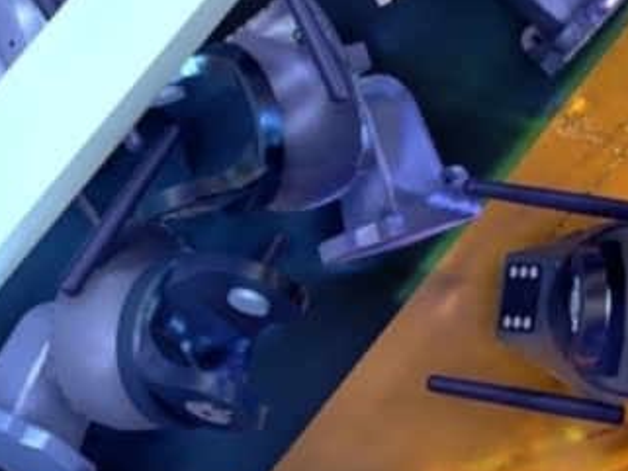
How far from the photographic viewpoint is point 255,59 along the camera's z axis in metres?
0.875

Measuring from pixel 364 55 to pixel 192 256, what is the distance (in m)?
0.180

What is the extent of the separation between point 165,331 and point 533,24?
0.339 meters

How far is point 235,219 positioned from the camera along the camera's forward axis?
996 mm

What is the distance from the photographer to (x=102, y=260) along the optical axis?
0.889 meters

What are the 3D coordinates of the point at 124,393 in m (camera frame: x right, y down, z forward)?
(-0.110, 0.092, 0.867)

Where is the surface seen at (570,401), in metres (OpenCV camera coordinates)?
(0.157, 0.102, 0.921)

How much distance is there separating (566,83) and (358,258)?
186mm

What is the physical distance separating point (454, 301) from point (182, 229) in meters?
0.187

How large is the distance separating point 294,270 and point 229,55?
0.599ft

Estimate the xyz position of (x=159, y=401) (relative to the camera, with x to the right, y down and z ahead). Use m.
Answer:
(-0.089, 0.095, 0.861)

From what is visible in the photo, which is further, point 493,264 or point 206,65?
point 493,264

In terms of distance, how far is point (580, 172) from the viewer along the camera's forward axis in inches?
40.02

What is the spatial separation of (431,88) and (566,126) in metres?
0.095

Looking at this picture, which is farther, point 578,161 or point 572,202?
point 578,161

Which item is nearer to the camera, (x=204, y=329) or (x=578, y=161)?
(x=204, y=329)

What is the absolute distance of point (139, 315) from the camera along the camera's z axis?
2.783 ft

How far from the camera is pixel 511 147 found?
101.7 centimetres

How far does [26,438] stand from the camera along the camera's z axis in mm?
871

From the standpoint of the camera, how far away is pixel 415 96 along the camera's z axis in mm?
1013

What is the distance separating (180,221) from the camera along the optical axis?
39.09 inches
